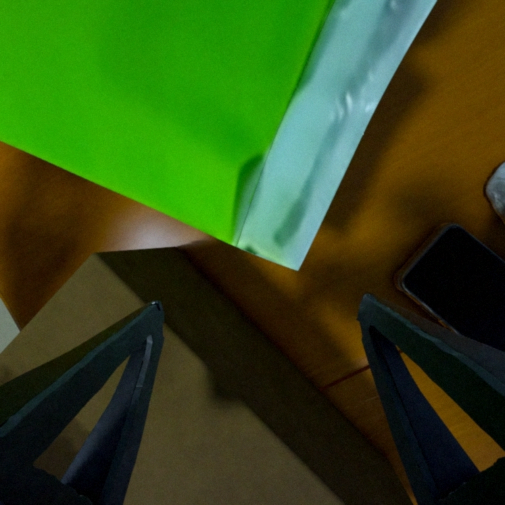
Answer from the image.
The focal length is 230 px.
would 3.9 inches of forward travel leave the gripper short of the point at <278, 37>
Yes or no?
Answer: No
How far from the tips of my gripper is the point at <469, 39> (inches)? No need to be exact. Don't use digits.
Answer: Twelve inches
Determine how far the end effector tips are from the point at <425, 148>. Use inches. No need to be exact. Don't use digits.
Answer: Nine inches
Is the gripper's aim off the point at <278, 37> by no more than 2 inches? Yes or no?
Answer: No
